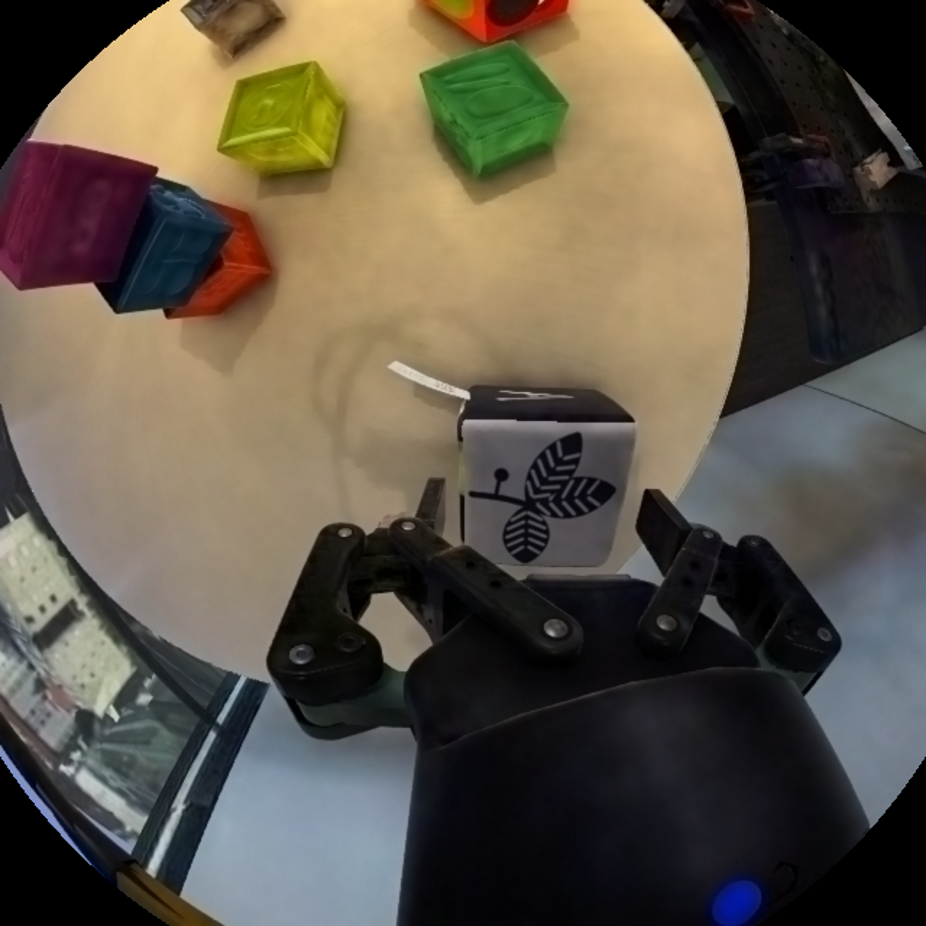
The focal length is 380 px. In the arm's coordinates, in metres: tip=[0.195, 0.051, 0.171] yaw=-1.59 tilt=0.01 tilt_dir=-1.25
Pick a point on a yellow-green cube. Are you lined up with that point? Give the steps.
Yellow-green cube: at (269, 133)
Where the gripper would land: (526, 440)
Gap right in the image ≈ -0.145 m
Gap up in the image ≈ 0.186 m
Image right, in the arm's axes = (cos(yaw), sin(yaw)) = (cos(-1.59), sin(-1.59)) = (-0.019, -1.000)
Image up, in the arm's axes = (-sin(yaw), cos(yaw)) = (1.000, -0.019)
Move = gap right * image right + gap up * image up = -0.145 * (-0.019, -1.000) + 0.186 * (1.000, -0.019) = (0.189, 0.141) m
New position = tip + move = (0.195, 0.051) + (0.189, 0.141) = (0.384, 0.192) m
Distance to move = sqrt(0.189^2 + 0.141^2) = 0.236 m
Lined up (within 0.02 m)? 0.236 >= 0.02, so no
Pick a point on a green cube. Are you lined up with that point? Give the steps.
Green cube: at (470, 93)
Where the gripper would land: (526, 440)
Gap right in the image ≈ -0.040 m
Gap up in the image ≈ 0.197 m
Image right, in the arm's axes = (cos(yaw), sin(yaw)) = (cos(-1.59), sin(-1.59)) = (-0.019, -1.000)
Image up, in the arm's axes = (-sin(yaw), cos(yaw)) = (1.000, -0.019)
Move = gap right * image right + gap up * image up = -0.040 * (-0.019, -1.000) + 0.197 * (1.000, -0.019) = (0.198, 0.036) m
New position = tip + move = (0.195, 0.051) + (0.198, 0.036) = (0.393, 0.087) m
Distance to move = sqrt(0.198^2 + 0.036^2) = 0.201 m
Lined up (within 0.02 m)? 0.201 >= 0.02, so no
